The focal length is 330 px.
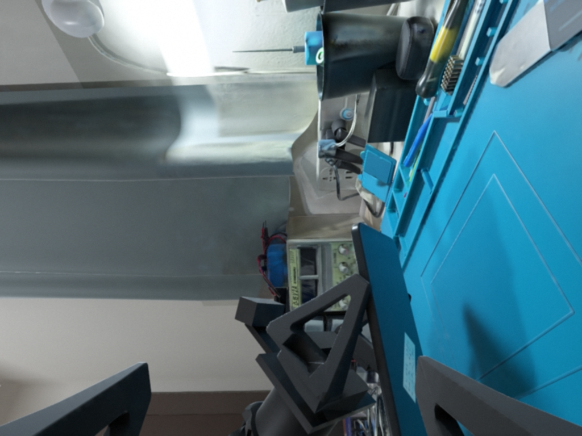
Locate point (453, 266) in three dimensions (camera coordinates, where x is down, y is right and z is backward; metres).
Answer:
(0.043, 0.146, -0.300)

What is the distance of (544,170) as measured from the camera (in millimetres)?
187

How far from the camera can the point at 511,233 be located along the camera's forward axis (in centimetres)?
21.7

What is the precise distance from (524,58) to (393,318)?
185mm

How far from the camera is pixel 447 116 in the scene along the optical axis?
0.28 metres

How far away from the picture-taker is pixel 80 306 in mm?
1171

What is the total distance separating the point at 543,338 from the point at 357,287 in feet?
0.36

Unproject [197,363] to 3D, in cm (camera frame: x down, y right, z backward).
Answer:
(74.0, -47.5, -170.0)

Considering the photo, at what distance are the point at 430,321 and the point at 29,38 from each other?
2.145 feet

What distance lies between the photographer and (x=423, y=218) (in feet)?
1.19

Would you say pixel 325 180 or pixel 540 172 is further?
pixel 325 180

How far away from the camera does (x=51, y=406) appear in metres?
0.08

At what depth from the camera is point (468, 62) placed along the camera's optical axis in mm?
249

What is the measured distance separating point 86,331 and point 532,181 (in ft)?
5.18

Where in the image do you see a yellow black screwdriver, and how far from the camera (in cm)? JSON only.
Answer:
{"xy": [455, 18], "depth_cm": 25.9}

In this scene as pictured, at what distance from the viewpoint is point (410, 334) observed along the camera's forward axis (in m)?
0.26

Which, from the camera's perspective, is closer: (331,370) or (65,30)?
(331,370)

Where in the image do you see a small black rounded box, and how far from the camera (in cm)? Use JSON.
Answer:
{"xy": [416, 47], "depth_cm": 33.7}

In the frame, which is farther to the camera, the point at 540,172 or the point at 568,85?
the point at 540,172
